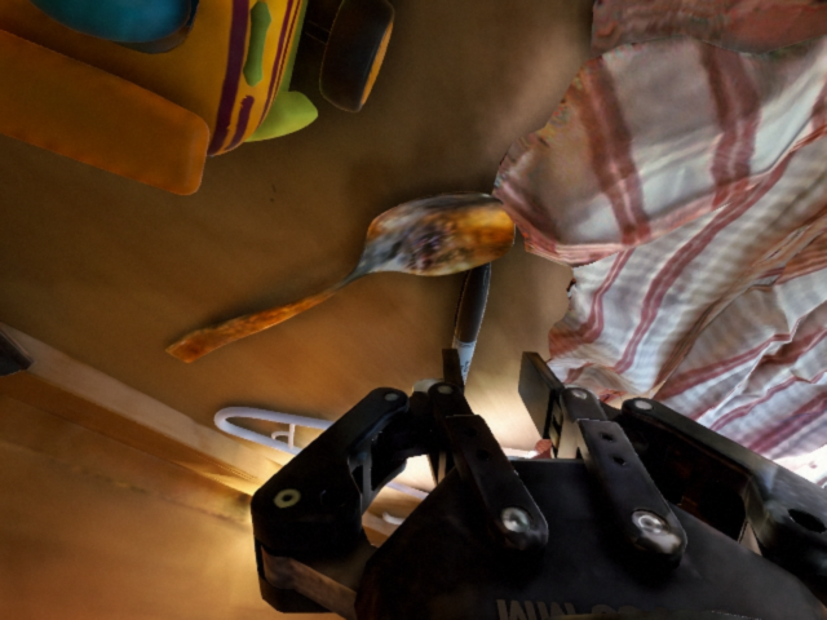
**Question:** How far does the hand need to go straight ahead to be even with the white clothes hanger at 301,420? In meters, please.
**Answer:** 0.073 m

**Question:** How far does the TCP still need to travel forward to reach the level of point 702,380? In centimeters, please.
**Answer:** 1.0 cm

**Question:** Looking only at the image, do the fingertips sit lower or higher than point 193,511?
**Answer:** Higher

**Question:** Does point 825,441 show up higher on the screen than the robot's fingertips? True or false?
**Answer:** False

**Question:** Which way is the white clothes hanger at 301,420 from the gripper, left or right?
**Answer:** Left

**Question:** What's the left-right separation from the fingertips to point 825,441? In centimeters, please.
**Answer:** 19.8 cm to the right

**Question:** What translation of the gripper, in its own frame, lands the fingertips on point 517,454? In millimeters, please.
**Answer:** 50 mm to the right / 127 mm down / 100 mm forward

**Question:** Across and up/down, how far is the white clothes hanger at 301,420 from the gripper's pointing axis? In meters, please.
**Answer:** 0.119 m to the left / 0.079 m down

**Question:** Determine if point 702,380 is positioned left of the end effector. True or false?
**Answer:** False

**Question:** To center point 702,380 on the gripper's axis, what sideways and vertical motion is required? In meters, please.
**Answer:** 0.109 m to the right / 0.010 m down

